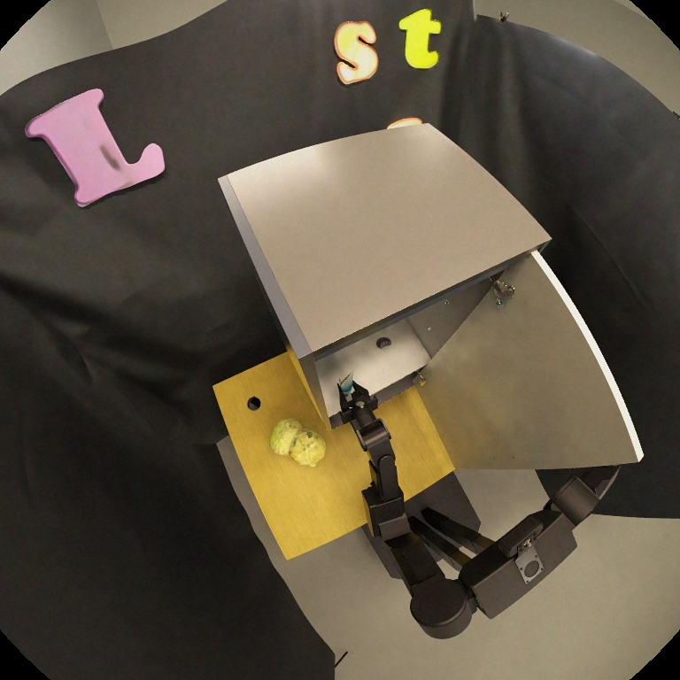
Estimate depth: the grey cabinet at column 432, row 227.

Approximately 0.360 m.

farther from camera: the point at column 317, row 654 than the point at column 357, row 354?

Yep

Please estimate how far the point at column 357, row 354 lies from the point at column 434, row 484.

Looks like 1.087 m.

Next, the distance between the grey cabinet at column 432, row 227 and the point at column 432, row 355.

0.616 m

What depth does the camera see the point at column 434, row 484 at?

Close to 1.545 m.

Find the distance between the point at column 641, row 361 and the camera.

Estimated at 0.786 m.

